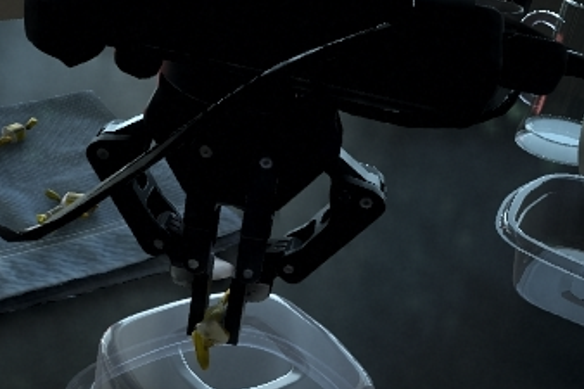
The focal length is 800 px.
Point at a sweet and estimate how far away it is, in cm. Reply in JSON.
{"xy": [215, 320], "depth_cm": 38.4}
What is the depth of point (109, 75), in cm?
97.4
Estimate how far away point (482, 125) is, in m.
0.932
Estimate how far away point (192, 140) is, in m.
0.337
